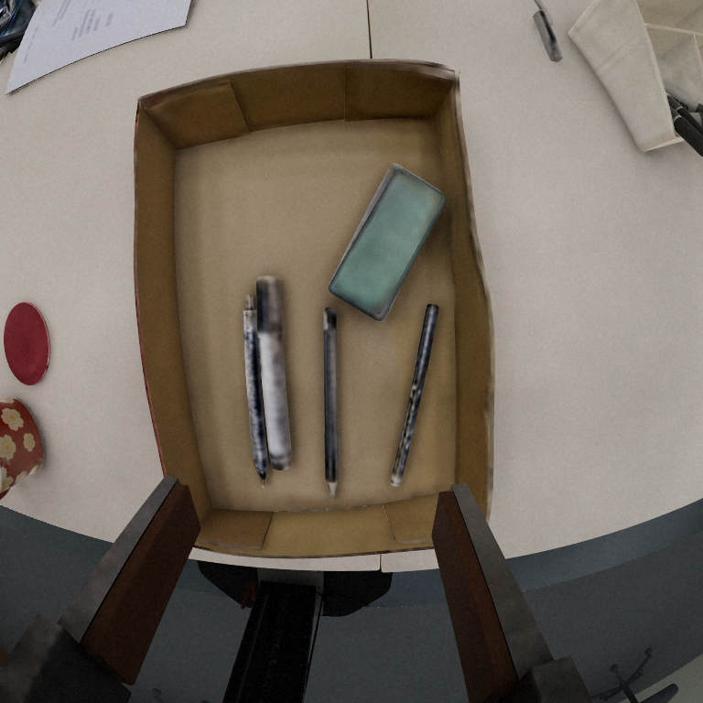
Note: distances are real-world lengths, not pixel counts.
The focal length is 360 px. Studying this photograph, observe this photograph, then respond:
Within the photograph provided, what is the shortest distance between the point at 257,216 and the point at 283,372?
12.2cm

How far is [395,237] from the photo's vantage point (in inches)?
9.05

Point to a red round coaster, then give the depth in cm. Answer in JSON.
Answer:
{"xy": [36, 342], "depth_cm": 27.3}

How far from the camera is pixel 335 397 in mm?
269

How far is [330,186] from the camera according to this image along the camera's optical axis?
0.256 metres

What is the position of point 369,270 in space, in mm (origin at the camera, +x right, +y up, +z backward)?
(12, 53, -233)

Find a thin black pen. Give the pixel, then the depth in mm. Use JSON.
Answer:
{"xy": [427, 323], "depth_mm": 260}

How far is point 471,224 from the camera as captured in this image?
8.25 inches

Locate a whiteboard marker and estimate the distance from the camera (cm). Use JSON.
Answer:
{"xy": [275, 369], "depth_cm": 25.7}

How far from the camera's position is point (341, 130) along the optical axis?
25.0 cm

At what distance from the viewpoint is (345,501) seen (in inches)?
11.37

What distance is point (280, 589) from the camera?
0.744 m

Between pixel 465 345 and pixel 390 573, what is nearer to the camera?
pixel 465 345

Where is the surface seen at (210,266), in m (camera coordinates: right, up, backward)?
(-0.111, 0.067, -0.264)

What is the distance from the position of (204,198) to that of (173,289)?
79 mm

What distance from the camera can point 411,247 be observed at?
9.08 inches

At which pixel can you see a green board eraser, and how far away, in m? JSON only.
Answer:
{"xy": [372, 266], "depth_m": 0.233}

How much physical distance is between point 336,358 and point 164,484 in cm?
19.9

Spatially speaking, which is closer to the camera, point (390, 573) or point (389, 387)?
point (389, 387)

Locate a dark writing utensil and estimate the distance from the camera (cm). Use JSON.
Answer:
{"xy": [331, 436], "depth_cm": 27.0}

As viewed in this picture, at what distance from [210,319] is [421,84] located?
0.782 ft
